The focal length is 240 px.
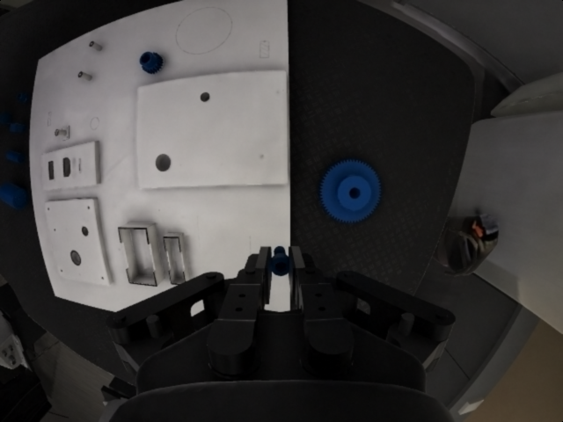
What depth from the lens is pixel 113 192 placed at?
227 mm

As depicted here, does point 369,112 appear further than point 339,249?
No

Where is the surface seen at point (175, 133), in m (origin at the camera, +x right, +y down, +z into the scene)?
(-0.099, -0.073, 0.203)

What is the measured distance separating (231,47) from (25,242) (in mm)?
452

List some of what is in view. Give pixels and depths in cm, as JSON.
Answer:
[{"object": "small blue fastener", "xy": [282, 268], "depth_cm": 15.2}, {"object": "large blue cylinder", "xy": [9, 194], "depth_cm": 19.7}, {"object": "large blue gear", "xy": [339, 172], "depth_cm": 22.2}]

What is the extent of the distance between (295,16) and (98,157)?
26.7 cm

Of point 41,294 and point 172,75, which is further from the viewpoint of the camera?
point 41,294

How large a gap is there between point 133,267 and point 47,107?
10.32 inches

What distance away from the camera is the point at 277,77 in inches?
7.67

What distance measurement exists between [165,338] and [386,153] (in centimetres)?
24.1

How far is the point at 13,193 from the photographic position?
0.199 m

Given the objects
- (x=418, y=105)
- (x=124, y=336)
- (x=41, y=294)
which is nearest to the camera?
(x=124, y=336)

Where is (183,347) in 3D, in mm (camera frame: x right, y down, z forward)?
(-29, 41, 60)

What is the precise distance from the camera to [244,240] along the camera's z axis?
0.782ft

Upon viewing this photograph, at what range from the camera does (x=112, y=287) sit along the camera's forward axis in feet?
0.822

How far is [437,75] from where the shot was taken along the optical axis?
0.687ft

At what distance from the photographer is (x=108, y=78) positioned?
7.88 inches

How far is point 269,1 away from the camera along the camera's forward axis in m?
0.188
